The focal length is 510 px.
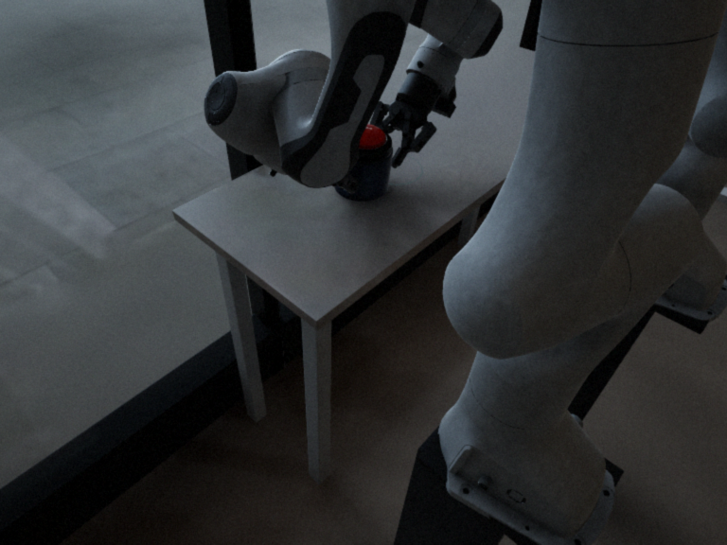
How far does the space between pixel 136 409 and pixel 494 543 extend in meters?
0.88

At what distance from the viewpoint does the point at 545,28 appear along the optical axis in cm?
35.5

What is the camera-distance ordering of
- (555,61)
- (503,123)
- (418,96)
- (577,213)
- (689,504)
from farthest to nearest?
(689,504) → (503,123) → (418,96) → (577,213) → (555,61)

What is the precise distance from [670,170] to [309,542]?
1080mm

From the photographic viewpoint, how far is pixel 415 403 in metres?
1.51

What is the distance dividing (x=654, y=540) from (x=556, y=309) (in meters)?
1.21

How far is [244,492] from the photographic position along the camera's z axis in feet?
4.23

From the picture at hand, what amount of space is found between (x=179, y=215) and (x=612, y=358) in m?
0.88

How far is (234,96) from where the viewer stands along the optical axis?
0.63 m

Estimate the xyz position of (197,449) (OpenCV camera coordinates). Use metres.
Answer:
(-0.453, 0.483, 1.363)

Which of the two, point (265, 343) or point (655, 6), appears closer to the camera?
point (655, 6)

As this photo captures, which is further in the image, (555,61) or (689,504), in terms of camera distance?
(689,504)

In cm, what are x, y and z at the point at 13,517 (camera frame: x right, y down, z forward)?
(-71.3, 49.8, 99.7)

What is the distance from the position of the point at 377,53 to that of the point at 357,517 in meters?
1.12

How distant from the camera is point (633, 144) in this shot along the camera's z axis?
35.1 centimetres

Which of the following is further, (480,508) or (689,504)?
(689,504)

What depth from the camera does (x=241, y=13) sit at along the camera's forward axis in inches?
33.62

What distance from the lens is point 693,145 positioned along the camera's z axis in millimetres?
812

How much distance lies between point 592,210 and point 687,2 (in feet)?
0.43

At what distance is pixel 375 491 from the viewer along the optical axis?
131.6 centimetres

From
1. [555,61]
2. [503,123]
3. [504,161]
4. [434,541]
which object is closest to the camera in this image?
[555,61]

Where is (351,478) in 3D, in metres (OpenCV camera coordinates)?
(-0.033, 0.539, 1.336)

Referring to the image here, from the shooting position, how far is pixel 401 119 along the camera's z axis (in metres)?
1.00
